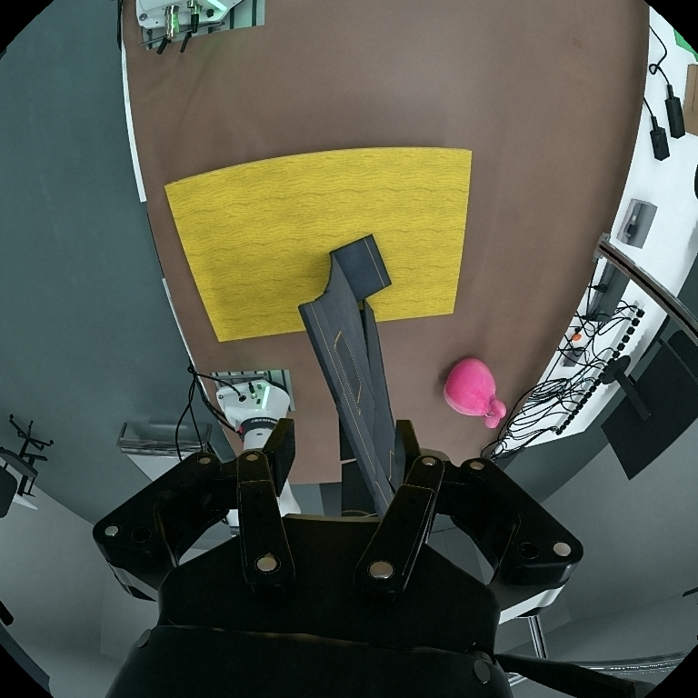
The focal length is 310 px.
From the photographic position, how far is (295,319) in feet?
2.142

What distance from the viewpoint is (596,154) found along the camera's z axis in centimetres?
50.1

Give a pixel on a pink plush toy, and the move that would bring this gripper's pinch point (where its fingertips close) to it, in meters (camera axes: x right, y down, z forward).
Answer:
(463, 381), offset (0.332, 0.048, 0.712)

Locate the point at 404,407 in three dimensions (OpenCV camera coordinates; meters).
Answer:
(0.194, 0.203, 1.066)

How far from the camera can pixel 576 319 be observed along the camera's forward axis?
890 millimetres

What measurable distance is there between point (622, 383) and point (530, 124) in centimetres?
128.3

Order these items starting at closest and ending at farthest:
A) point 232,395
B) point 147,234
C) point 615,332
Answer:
point 232,395 < point 615,332 < point 147,234

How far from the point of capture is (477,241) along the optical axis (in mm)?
665

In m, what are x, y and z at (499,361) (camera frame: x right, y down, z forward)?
(0.498, 0.041, 0.962)

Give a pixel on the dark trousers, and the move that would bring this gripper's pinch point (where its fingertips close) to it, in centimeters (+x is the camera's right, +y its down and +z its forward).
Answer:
[364, 403], offset (1.8, 1.1, 16.5)

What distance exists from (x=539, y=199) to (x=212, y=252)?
0.728 m

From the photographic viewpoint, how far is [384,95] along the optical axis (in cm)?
44.0

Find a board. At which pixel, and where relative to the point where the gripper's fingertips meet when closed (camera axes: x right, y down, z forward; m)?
[279,223], offset (-0.120, -0.264, 0.349)

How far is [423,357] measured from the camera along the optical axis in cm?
90.7

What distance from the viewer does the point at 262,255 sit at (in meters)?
0.546

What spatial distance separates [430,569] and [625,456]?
1726mm

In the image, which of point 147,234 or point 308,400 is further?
point 147,234

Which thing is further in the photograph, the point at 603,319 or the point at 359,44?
the point at 603,319

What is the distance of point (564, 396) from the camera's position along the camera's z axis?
3.931ft

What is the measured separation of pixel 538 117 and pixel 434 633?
31.14 inches
